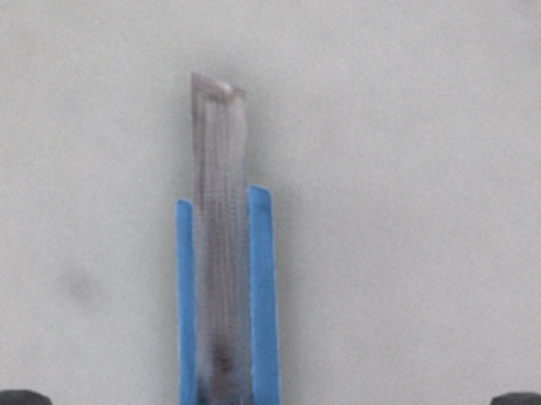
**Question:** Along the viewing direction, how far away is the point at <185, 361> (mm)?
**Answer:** around 175 mm

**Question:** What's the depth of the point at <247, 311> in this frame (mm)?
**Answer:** around 177 mm

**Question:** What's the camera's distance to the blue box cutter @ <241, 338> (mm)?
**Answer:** around 178 mm

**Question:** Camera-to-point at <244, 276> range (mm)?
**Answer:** around 177 mm

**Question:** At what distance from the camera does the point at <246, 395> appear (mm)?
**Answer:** around 178 mm

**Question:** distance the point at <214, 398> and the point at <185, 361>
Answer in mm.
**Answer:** around 9 mm

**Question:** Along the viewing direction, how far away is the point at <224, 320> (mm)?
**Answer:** around 177 mm

